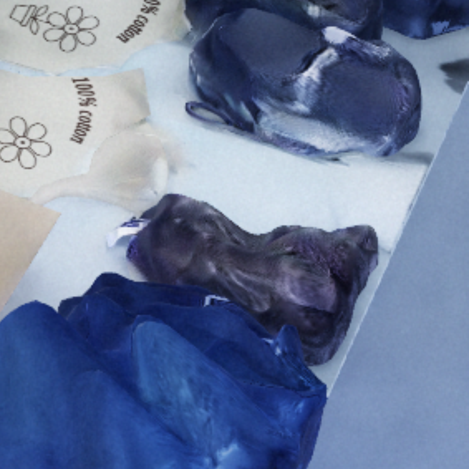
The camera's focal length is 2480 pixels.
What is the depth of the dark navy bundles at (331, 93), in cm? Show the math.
True size ≈ 46.4 cm
Edges: (189, 61), (420, 114)
Apparent size = √((420 - 189)² + (114 - 61)²) = 237 px
Distance from the camera = focal length × true size / apparent size = 2480 × 46.4 / 237 = 485.5 cm
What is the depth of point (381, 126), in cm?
480.9
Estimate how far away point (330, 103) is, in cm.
482.3
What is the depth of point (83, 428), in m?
3.83
